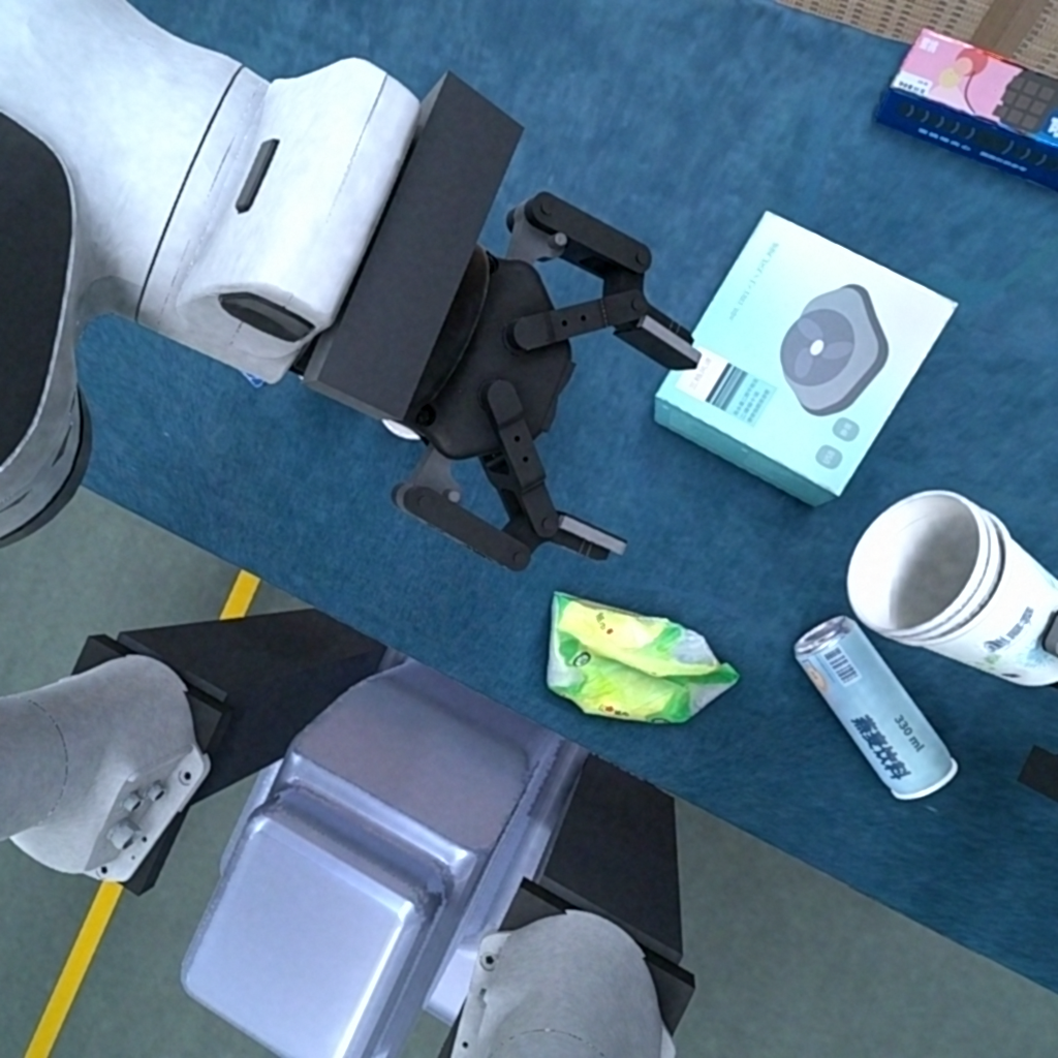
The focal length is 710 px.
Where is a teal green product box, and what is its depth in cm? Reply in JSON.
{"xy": [832, 347], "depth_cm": 54.2}
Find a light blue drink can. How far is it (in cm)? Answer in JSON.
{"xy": [910, 775], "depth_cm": 55.3}
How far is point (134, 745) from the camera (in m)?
0.638
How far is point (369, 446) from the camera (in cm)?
70.6
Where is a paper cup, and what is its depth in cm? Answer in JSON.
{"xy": [902, 612], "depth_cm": 36.5}
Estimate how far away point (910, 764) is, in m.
0.552
